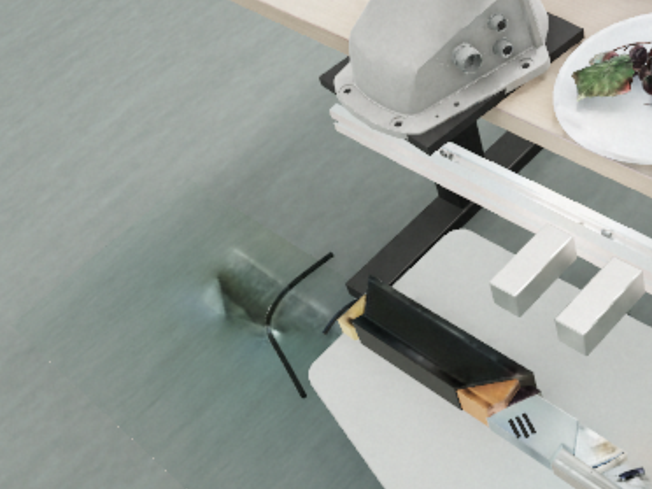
What's the distance to the point at column 419, row 46 from the camera position? [centimetres] Leave out the unit.

98.2

Could you work out the distance between the point at column 626, row 162 and the point at column 584, row 48? [centimetres] Leave out the unit.

14.4

dist the point at column 623, row 269 to the point at column 507, row 107? [centimetres] Leave out the unit.

20.2

depth from camera for the point at column 589, row 291
[centimetres] Leave out the unit.

89.4

